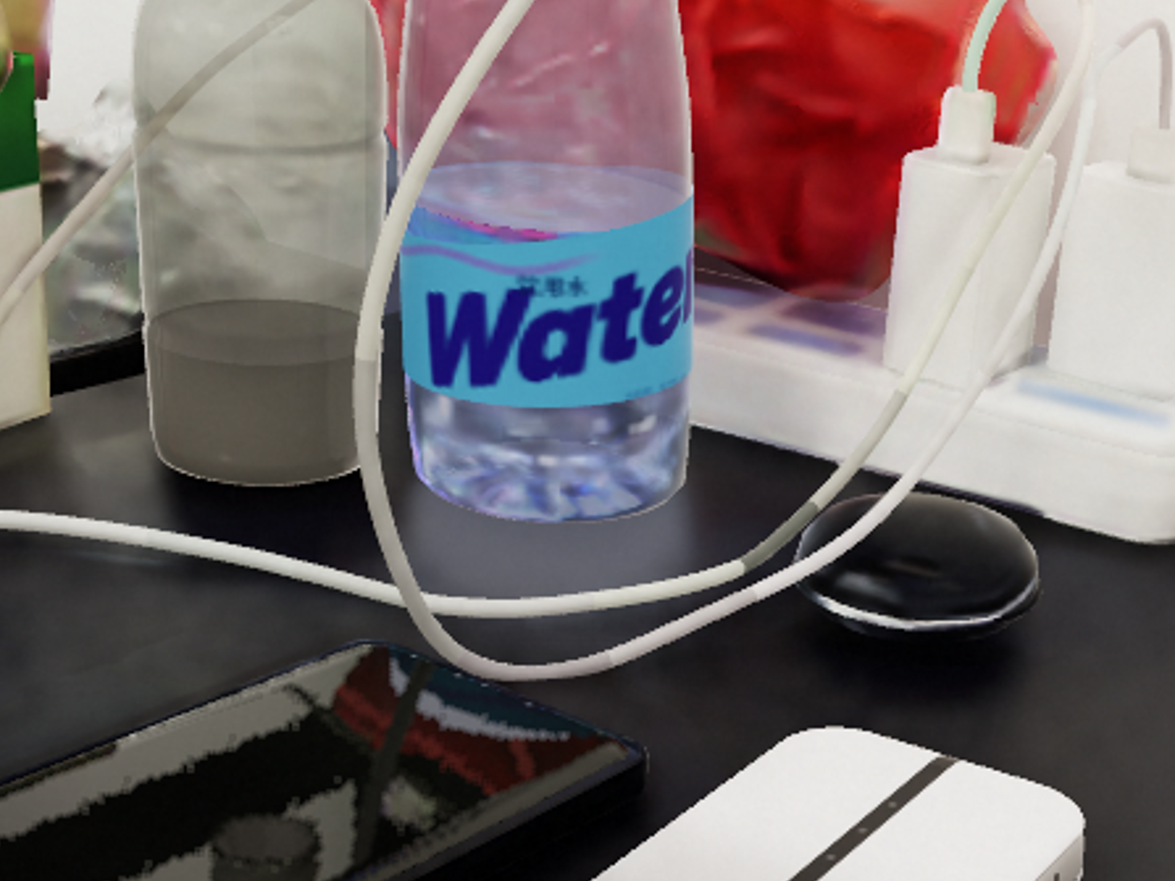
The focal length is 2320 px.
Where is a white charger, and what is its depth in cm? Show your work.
Position in the image: (1128, 245)
Endpoints: (1121, 388), (1161, 129)
Span in pixels = sqrt((1161 - 1121)^2 + (388 - 129)^2) = 262 px
Real span ≈ 6.7 cm
Depth = focal length * real span / span in pixels = 2320 * 6.7 / 262 = 59.3 cm
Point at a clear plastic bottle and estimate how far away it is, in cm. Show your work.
Position in the image: (287, 101)
Endpoints: (136, 207), (385, 207)
Span in pixels = 385 - 136 = 249 px
Real span ≈ 5.8 cm
Depth = focal length * real span / span in pixels = 2320 * 5.8 / 249 = 54.0 cm
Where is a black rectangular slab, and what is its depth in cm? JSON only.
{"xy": [193, 856], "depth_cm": 39.1}
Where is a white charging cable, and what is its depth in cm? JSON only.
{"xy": [511, 19], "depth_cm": 45.0}
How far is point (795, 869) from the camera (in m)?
0.390
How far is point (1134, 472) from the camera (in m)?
0.582
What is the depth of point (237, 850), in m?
0.394
